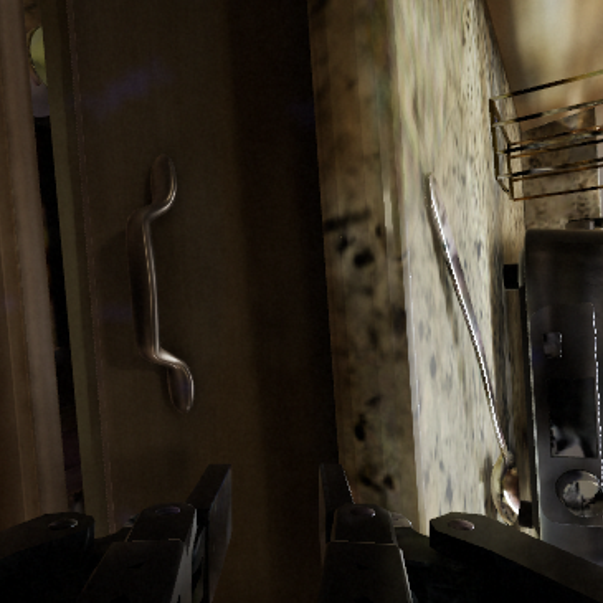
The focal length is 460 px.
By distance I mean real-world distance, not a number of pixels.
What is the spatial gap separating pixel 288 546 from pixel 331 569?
16.2 centimetres

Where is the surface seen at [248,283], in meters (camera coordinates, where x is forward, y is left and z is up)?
(0.211, 0.024, 0.008)

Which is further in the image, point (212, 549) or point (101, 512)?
point (101, 512)

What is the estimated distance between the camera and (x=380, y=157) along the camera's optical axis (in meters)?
0.152

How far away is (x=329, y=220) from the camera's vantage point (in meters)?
0.162

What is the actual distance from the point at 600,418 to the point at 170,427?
12.59 inches

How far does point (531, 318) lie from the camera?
14.30 inches

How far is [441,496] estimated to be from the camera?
0.593 feet

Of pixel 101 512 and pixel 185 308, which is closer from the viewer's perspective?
pixel 185 308

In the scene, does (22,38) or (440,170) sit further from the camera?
(22,38)

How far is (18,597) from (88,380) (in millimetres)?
227

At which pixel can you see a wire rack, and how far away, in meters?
(557, 83), 0.350 meters

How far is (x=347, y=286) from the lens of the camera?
0.158 metres

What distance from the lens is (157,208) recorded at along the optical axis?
0.220 metres

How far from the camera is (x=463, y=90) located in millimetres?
272

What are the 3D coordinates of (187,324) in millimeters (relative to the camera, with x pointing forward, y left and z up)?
(231, 57, -12)

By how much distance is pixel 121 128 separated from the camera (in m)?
0.247

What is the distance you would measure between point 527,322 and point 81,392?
332 mm
